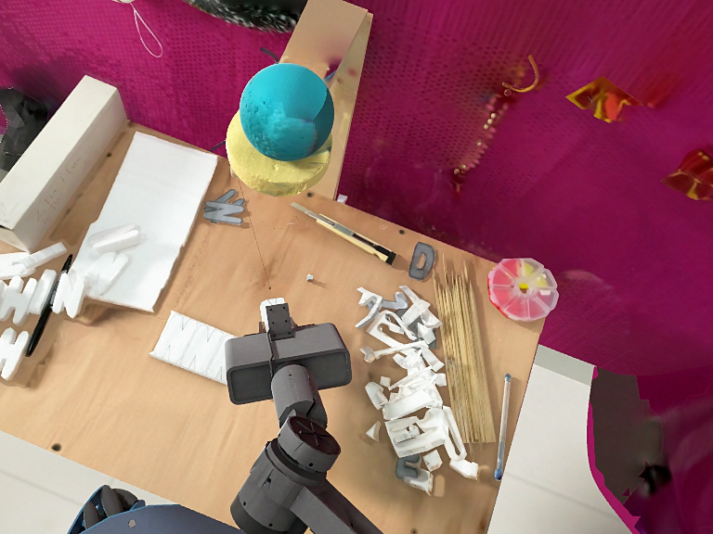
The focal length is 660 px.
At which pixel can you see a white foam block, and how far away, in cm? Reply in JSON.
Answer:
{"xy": [196, 353], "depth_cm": 87.8}

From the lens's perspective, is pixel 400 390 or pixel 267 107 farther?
pixel 400 390

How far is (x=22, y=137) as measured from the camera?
144.6cm

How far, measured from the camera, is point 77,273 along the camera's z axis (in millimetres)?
904

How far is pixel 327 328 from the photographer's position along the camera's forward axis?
78.8cm

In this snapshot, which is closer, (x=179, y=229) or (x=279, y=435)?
(x=279, y=435)

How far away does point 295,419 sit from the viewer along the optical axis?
600 millimetres

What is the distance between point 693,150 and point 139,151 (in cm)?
77.1

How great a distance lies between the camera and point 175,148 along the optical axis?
1.00 metres

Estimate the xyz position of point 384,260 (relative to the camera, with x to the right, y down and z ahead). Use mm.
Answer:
(42, -9, 974)

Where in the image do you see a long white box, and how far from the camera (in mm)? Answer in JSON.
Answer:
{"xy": [31, 199], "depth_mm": 877}

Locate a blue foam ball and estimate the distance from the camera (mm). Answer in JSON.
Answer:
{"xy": [286, 105], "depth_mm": 537}

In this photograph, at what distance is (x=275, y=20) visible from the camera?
0.85 m

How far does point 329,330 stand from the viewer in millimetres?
782

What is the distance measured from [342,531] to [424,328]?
0.42 metres

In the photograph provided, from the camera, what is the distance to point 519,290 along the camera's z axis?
0.96m

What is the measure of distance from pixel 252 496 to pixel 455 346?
433 mm

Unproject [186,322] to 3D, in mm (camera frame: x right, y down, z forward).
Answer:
(-232, 75, 894)

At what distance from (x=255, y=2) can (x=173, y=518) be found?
2.813 ft

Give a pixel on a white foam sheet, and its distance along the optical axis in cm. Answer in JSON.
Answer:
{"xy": [163, 208], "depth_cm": 96.0}

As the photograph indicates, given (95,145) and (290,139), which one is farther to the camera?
(95,145)
